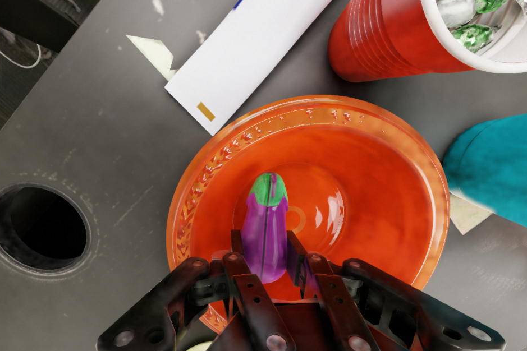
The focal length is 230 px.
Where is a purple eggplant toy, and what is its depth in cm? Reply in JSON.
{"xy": [261, 201], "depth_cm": 14.4}
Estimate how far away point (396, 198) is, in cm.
15.6
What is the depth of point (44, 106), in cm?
16.2
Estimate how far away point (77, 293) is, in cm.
20.7
